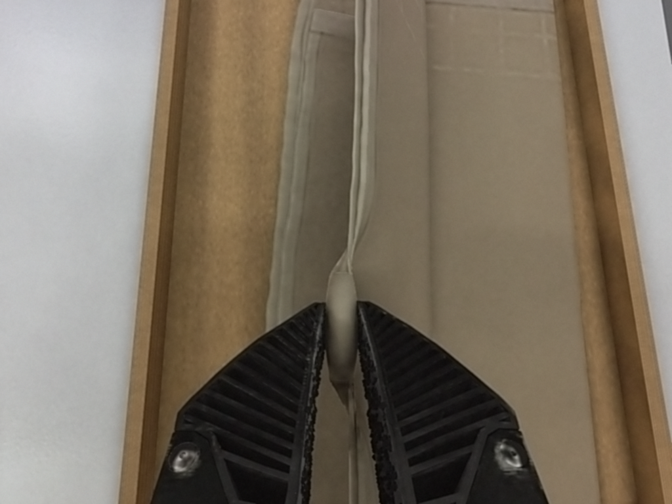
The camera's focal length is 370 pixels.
Sideways, where's the wooden tray @ column 143, row 426 compared to the fingertips?
9.4 centimeters left
How far away along the pointing direction is the wooden tray @ column 143, row 426 from the gripper fingertips?
approx. 0.8 centimeters
